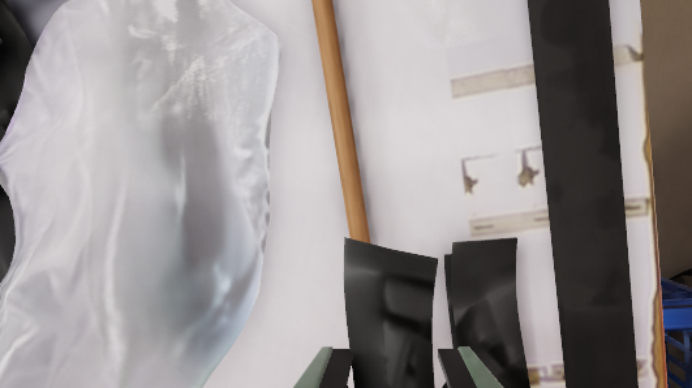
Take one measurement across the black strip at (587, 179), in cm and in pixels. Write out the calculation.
Physical span ≈ 3.7 cm
Edges: (546, 183), (622, 177)
Span in the image = √((622 - 546)² + (183 - 177)²) = 76 px
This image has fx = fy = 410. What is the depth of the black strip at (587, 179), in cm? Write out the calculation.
Depth = focal length · physical span / span in the image = 410 · 3.7 / 76 = 20.0 cm
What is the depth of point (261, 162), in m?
0.207
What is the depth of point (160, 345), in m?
0.193
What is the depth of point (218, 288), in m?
0.216
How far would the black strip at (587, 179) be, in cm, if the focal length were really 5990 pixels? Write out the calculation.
Depth = focal length · physical span / span in the image = 5990 · 3.7 / 76 = 291.6 cm
